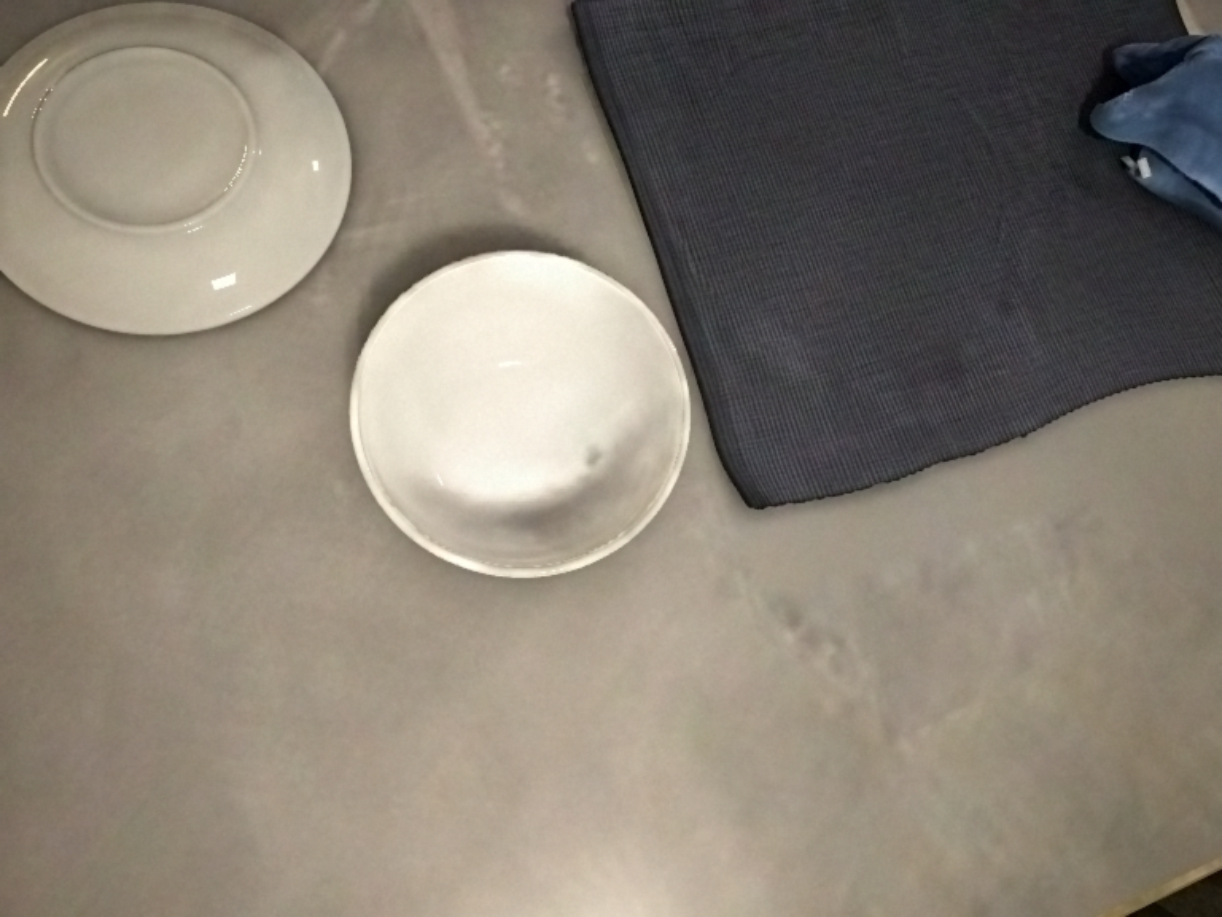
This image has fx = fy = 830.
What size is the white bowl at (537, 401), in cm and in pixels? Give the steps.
Physical size ≈ 15.3 cm
Opposite edges: (350, 413), (690, 413)
Size in pixels = 690 - 350 = 340 px
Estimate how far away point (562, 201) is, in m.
0.485
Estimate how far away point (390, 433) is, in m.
0.411
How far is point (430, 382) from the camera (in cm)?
43.4
